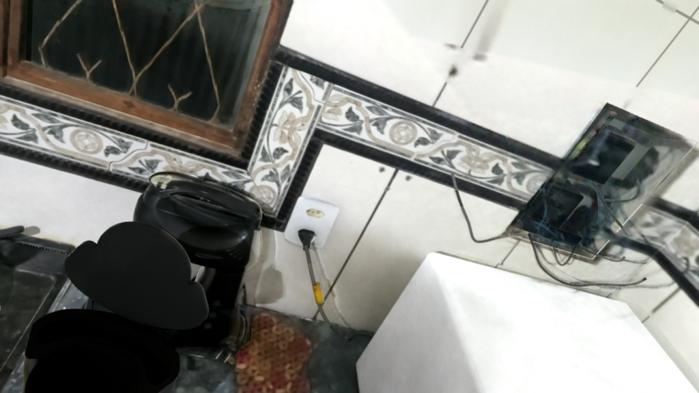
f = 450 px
- Which is closest to the camera between the wall socket near x=323, y=214 and the coffee maker near x=103, y=344?
= coffee maker
- Let me know the depth of the patterned mat near x=280, y=351. Answer in inches. No need to be exact.
= 38
- Which is the more distant of pixel x=91, y=286 and pixel x=233, y=95?
= pixel x=233, y=95
- What is the distance between the camera and pixel x=165, y=60 (inches)? No need to be exact.
= 30
- Check which of pixel x=125, y=360 and pixel x=140, y=198 is farther from the camera.
= pixel x=140, y=198
- From where the camera is, is pixel x=160, y=46 the more distant one compared to pixel x=216, y=341? (Y/N)
= N
- Kindly provide the distance between pixel x=233, y=95 and the coffee maker near x=103, y=344. Answer in inches. No need to be exact.
= 18
